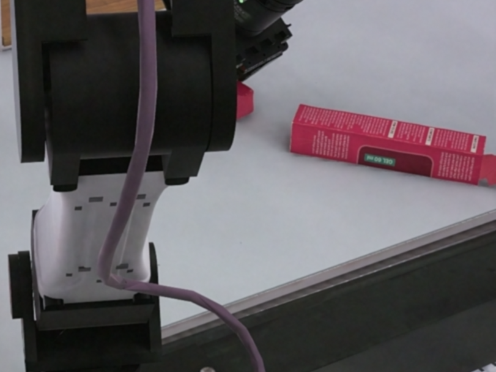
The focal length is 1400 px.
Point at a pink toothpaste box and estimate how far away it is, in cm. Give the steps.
Position in the image: (360, 148)
Edges: (390, 170), (399, 121)
Apparent size = √((399 − 390)² + (170 − 121)²) = 50 px
Physical size ≈ 4.4 cm
Depth = focal length × physical size / apparent size = 1400 × 4.4 / 50 = 123.2 cm
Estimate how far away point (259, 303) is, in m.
1.05
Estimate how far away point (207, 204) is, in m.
1.14
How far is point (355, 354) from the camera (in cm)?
97.7
